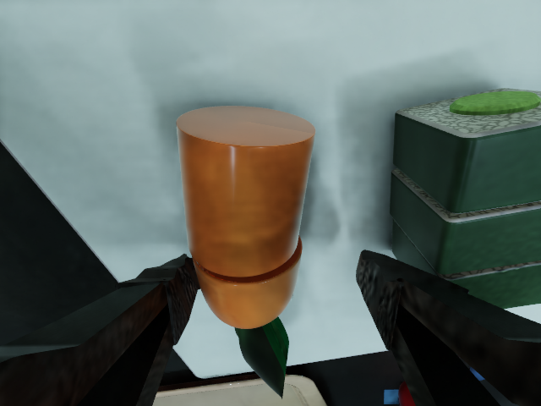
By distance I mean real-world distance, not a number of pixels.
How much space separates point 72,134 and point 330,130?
9.6 cm

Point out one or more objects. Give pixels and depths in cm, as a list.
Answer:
- sushi roll (476, 148): 5.5 cm

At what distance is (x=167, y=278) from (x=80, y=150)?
2.46 inches

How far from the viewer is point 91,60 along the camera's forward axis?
79mm

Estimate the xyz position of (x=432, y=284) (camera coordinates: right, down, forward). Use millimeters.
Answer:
(46, 23, 69)

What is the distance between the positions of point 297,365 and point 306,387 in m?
0.014

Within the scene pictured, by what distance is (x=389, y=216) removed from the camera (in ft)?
0.359

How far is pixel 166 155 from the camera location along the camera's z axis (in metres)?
0.095

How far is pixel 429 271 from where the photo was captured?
0.083m

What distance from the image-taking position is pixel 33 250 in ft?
0.413

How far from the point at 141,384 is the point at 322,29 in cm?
11.4

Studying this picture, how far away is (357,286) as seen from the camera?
0.131 metres

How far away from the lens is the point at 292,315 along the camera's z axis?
0.143 metres

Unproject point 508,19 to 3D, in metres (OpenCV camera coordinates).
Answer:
(0.073, -0.056, 0.074)

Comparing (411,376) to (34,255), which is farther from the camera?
(34,255)

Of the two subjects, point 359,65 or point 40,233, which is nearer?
point 359,65

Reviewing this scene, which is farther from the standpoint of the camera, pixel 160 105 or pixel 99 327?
pixel 160 105

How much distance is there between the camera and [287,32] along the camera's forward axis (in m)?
0.076
